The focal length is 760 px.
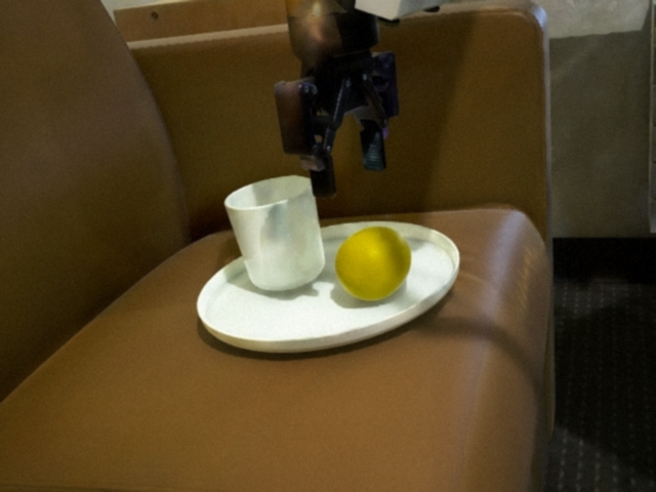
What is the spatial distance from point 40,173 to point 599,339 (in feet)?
3.603

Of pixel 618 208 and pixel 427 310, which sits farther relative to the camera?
pixel 618 208

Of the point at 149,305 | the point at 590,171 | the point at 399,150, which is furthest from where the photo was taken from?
the point at 590,171

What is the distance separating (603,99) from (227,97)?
0.858 metres

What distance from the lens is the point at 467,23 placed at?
91.9 cm

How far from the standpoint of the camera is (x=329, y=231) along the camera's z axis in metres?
0.886

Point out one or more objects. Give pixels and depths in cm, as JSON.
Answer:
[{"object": "white mug", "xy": [285, 245], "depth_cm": 74.5}]

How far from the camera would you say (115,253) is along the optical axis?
95.9cm

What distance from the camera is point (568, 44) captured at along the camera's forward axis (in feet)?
5.024

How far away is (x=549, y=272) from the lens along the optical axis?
38.46 inches

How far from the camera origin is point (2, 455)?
0.670 meters

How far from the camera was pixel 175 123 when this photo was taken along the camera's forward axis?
43.65 inches

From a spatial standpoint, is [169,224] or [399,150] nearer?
[399,150]

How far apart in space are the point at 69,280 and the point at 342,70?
0.433 meters

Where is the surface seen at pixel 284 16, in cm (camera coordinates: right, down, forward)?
(-6.8, -35.6, 118.3)

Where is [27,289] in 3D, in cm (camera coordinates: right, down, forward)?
(-31.9, 4.6, 80.8)

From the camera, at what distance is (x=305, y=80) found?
60.9 centimetres

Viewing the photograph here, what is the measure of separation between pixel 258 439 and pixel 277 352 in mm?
91
